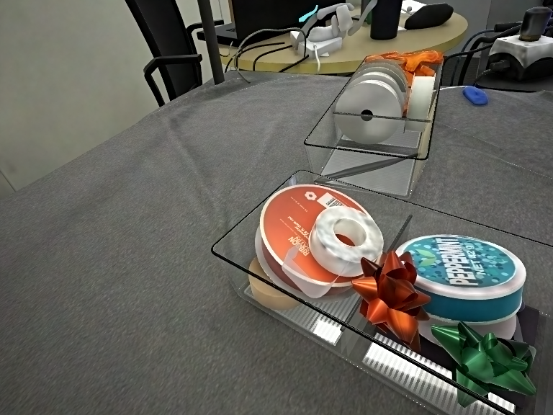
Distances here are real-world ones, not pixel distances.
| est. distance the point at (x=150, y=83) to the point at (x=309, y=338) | 101.5 cm |
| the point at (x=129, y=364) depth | 24.0 cm |
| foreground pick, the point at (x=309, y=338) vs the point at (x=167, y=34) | the point at (x=309, y=338) |
